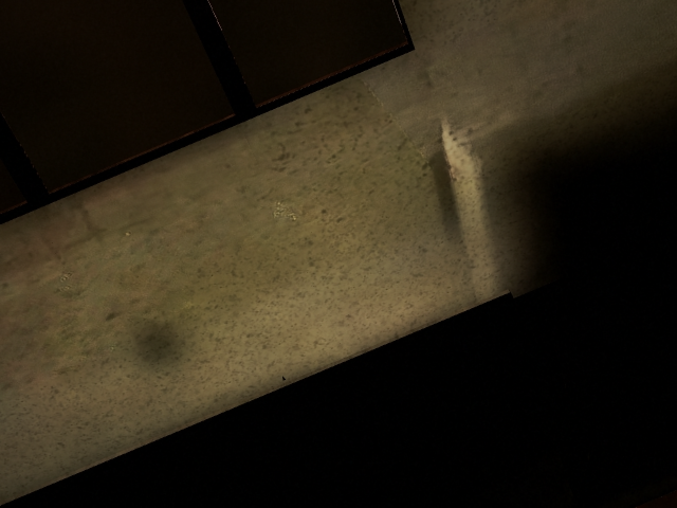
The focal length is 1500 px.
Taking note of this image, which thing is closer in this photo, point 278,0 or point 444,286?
point 278,0

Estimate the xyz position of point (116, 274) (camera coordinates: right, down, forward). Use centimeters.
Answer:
(-37.8, 3.5, 256.2)

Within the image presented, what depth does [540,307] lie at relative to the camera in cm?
288.6

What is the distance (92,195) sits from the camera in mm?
2449

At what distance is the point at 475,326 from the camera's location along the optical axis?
9.347 feet

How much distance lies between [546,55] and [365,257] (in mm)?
482

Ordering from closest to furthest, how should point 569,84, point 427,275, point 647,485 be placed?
point 569,84
point 427,275
point 647,485

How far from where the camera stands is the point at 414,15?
93.99 inches

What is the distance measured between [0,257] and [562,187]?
98.8 cm

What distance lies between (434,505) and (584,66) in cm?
106.2

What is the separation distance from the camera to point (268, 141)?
97.19 inches

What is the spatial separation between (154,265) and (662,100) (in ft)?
3.037

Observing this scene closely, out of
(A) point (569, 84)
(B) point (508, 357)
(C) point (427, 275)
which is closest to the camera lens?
(A) point (569, 84)

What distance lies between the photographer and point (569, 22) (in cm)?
247.0

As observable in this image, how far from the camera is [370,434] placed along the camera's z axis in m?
2.962

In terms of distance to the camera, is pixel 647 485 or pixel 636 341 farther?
pixel 647 485

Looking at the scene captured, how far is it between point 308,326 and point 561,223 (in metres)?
0.498

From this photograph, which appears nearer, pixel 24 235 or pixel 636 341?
pixel 24 235

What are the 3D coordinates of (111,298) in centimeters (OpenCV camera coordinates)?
(-39.1, 7.8, 259.2)

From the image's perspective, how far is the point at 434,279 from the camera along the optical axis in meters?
2.749

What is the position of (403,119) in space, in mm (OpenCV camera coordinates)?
(109, -225, 2508)

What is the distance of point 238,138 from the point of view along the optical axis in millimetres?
2450

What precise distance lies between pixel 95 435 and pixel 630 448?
45.28 inches
